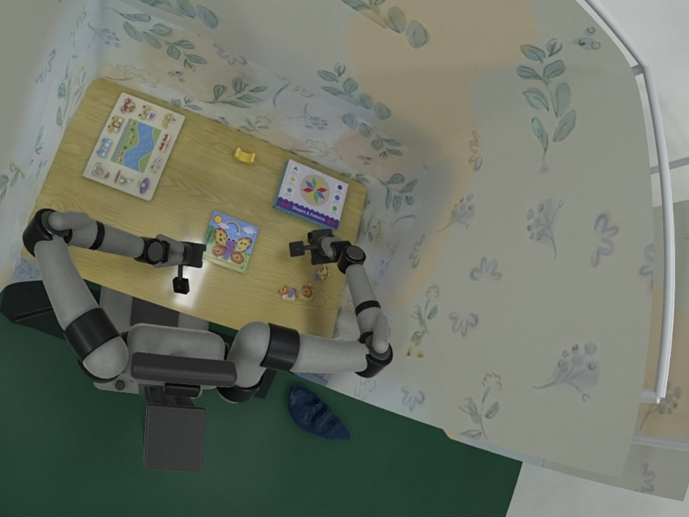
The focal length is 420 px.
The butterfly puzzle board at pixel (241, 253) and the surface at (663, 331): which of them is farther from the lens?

butterfly puzzle board at pixel (241, 253)

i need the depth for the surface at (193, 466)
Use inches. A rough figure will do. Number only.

27

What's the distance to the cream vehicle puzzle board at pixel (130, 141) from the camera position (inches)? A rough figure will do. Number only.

44

